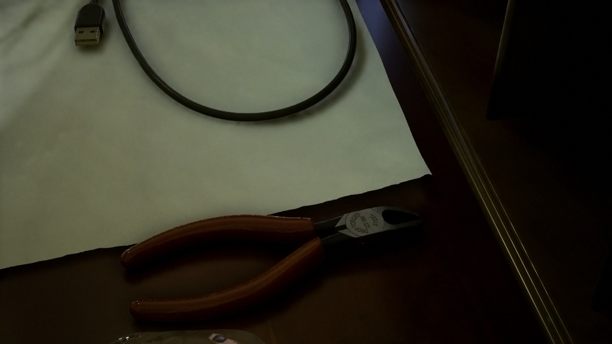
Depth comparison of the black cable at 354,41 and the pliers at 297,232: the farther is the black cable.
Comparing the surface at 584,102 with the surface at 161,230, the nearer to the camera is the surface at 161,230.
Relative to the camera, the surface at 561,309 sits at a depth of 14.3 in.
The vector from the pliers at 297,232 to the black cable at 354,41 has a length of 5.5 in.
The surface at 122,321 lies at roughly 14.2 in from the camera.
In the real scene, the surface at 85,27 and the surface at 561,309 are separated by 11.3 in, point to point.
